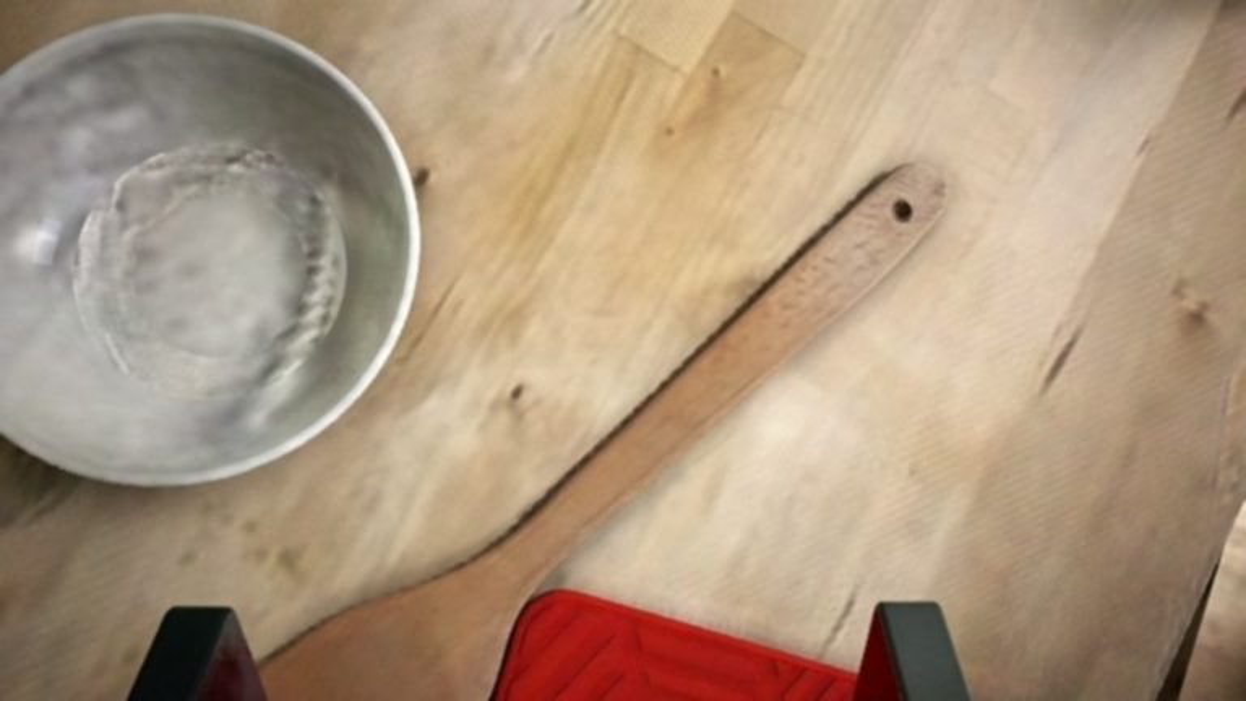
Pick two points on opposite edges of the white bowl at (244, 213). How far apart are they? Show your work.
Actual span ≈ 14.2 cm
Opposite edges: (210, 15), (210, 481)
Span in the image = 481 - 15 = 466 px
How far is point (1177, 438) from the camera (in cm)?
37.9
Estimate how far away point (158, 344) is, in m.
0.34
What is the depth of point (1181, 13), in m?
0.40
